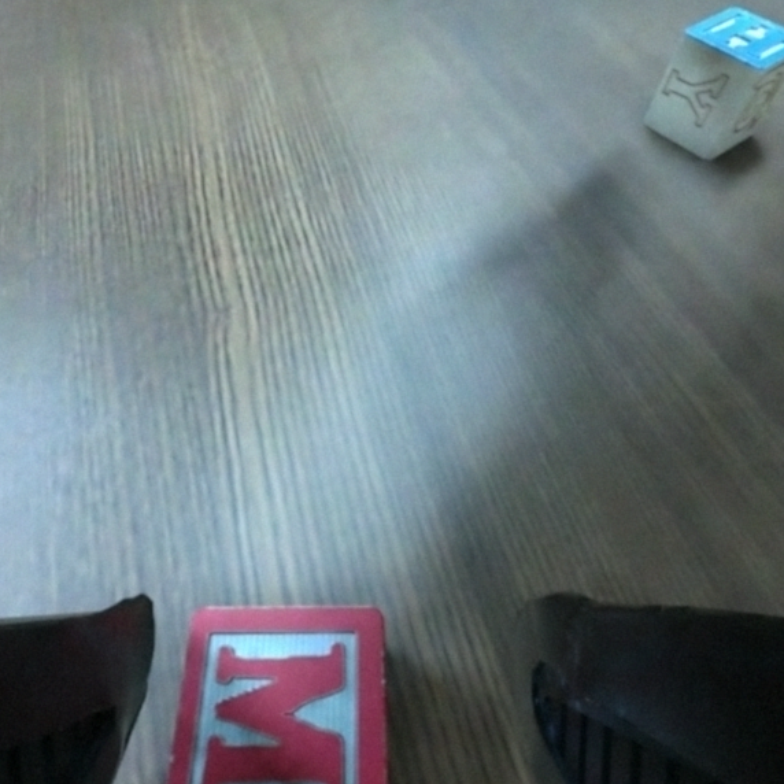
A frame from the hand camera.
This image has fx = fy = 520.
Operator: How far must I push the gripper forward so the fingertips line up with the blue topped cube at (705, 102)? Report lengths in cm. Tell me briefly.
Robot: Still 11.6 centimeters.
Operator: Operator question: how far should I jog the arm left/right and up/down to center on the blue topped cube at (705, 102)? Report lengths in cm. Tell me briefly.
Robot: The offset is 12.1 centimeters right and 13.7 centimeters up.
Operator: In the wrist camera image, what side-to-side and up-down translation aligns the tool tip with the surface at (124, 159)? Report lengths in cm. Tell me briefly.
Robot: Move 8.1 centimeters left and 12.0 centimeters up.
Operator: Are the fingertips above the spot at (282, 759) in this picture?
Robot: Yes.
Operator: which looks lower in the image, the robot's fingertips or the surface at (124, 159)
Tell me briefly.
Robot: The robot's fingertips are lower in the image.
